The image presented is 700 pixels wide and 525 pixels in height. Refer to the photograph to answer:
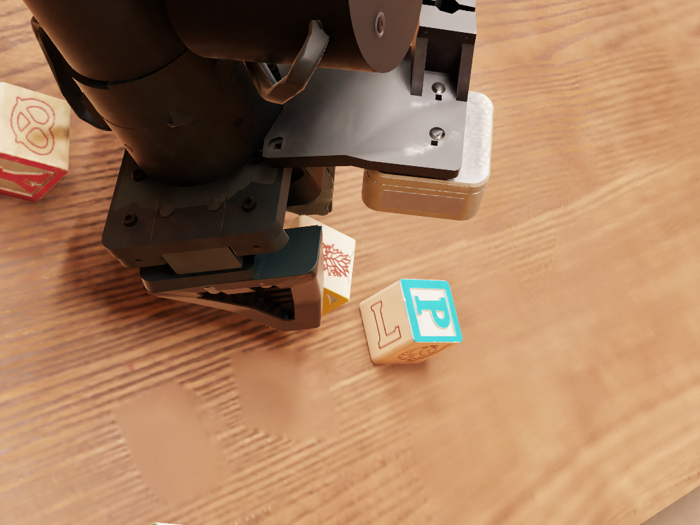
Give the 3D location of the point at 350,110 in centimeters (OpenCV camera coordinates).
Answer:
(0.0, -5.1, 43.5)

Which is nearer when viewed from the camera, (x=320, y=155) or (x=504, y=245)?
(x=320, y=155)

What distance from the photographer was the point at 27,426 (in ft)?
1.519

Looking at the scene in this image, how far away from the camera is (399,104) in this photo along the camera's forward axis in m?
0.439

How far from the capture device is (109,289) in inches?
19.94

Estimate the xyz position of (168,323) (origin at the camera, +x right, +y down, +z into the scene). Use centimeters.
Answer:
(-7.3, 2.5, 51.8)

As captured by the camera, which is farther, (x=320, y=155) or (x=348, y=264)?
(x=348, y=264)

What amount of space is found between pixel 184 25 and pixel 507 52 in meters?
0.394

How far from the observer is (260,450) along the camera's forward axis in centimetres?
52.2

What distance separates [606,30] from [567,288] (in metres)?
0.205

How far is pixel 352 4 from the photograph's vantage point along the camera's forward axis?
34.0 centimetres

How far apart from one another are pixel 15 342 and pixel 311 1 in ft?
0.652

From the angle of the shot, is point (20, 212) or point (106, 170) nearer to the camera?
point (20, 212)

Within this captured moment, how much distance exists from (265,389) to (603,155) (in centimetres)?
30.6

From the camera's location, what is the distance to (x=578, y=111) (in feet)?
2.470

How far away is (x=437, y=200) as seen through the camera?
440 millimetres

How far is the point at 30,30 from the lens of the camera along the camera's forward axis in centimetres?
53.1
